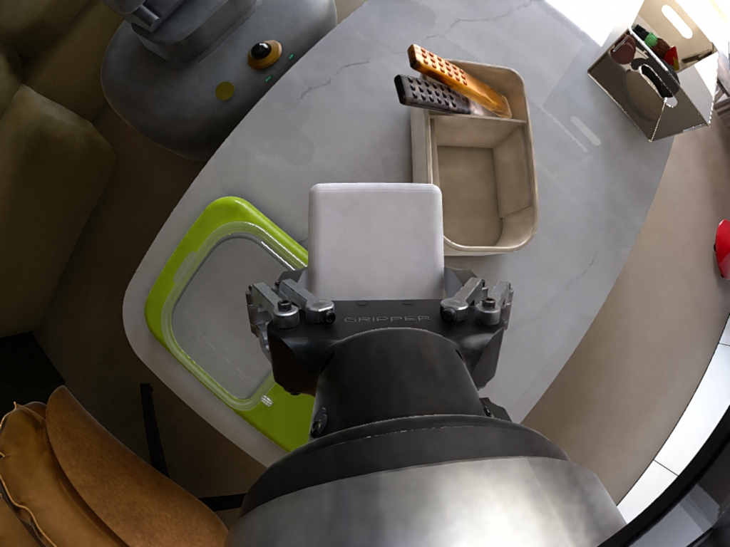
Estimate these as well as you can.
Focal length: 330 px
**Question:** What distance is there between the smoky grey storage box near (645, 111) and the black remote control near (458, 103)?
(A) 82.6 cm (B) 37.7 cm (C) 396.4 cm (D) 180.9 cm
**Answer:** B

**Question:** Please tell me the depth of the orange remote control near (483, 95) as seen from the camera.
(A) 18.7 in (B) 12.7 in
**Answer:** B

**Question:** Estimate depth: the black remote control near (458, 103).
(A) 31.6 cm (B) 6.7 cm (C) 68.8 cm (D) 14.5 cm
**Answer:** A

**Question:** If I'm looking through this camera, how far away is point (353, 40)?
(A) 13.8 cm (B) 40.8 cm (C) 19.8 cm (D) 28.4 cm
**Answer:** B

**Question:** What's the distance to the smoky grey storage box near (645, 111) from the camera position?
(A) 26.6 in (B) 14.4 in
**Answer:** B

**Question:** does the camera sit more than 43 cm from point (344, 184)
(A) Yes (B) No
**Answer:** B

